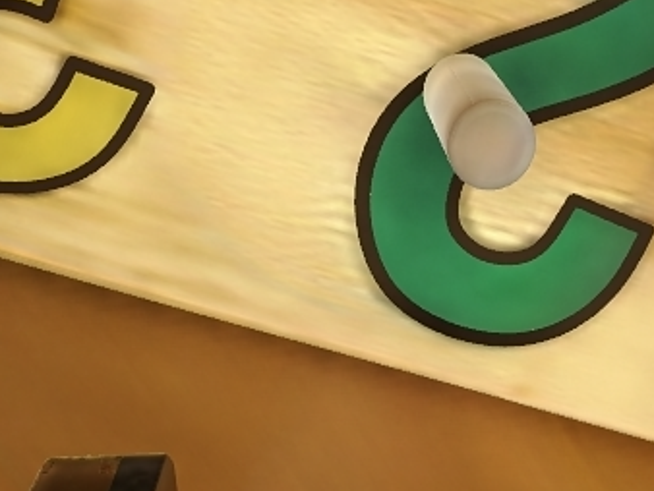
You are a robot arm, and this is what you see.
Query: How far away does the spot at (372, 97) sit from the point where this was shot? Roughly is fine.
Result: 5 in.
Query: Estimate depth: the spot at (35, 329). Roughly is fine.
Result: 6 in.
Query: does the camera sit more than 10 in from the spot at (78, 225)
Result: No.
